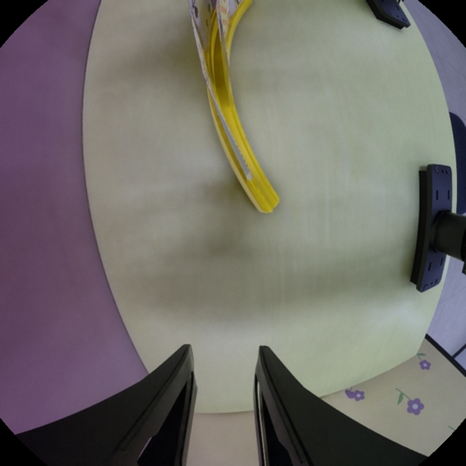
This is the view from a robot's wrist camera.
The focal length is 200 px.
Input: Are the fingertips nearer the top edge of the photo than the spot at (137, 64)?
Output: No.
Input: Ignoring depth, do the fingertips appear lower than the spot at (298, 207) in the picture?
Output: Yes.
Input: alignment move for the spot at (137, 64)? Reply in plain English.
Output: About 11cm to the left and 23cm up.
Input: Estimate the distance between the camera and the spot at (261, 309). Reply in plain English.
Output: The spot at (261, 309) sits about 24cm away.
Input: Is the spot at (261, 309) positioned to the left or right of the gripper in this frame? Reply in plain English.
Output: That's right.
